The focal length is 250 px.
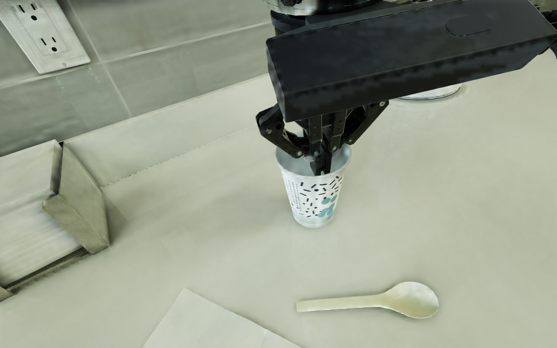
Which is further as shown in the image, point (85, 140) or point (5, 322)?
point (85, 140)

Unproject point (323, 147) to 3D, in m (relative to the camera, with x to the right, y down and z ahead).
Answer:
(0.052, -0.031, 0.279)

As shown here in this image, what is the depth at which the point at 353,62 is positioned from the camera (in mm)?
109

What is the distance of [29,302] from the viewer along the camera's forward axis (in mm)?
311

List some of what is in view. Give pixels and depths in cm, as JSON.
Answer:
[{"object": "rectangular container", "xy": [90, 229], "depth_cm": 33.4}, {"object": "spoon", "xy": [414, 303], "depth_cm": 26.0}]

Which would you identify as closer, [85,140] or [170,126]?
[85,140]

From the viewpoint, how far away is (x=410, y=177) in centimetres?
40.5

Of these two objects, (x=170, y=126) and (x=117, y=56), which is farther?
(x=170, y=126)

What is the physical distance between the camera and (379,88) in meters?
0.115

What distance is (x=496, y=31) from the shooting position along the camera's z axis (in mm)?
114

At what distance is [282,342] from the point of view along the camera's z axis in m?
0.246

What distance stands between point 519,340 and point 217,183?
0.423m

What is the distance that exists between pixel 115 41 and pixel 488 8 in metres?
0.472

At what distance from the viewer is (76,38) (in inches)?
14.23

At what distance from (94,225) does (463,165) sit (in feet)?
1.908

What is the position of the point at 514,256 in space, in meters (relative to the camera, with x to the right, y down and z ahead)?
(0.277, 0.097, 0.288)

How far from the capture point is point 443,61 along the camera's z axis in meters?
0.109

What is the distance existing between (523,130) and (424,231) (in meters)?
0.346
